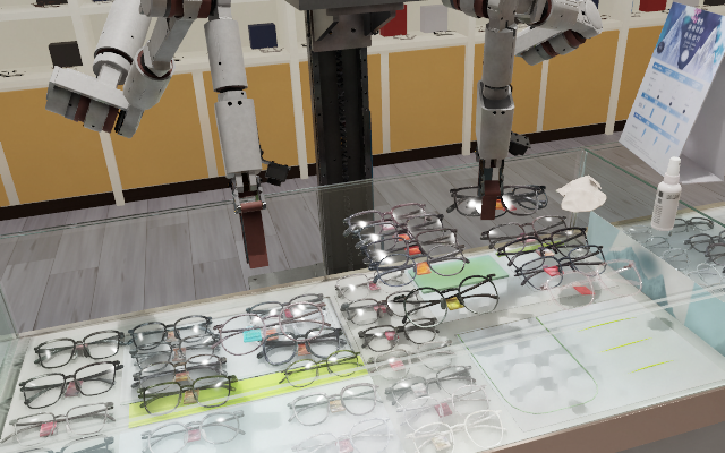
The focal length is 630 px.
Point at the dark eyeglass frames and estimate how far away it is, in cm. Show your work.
Position in the image: (451, 257)
Opposite edges: (377, 274), (464, 256)
Span in the image = sqrt((464 - 377)**2 + (274 - 256)**2) = 89 px
True span ~ 13.1 cm
Distance from the camera = focal length * true span / span in the image = 630 * 13.1 / 89 = 92.7 cm
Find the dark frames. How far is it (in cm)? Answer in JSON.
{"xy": [514, 202], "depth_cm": 98.1}
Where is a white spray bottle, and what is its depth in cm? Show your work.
Position in the image: (667, 202)
Opposite edges: (661, 231), (670, 184)
Span in the image = sqrt((670 - 661)**2 + (231 - 184)**2) = 48 px
True span ~ 7.6 cm
Distance from the camera = focal length * true span / span in the image = 630 * 7.6 / 48 = 99.8 cm
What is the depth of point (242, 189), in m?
0.71
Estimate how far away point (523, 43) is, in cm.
108.5
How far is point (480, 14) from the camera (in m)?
0.79
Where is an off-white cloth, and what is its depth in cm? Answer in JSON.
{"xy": [573, 196], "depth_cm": 106.6}
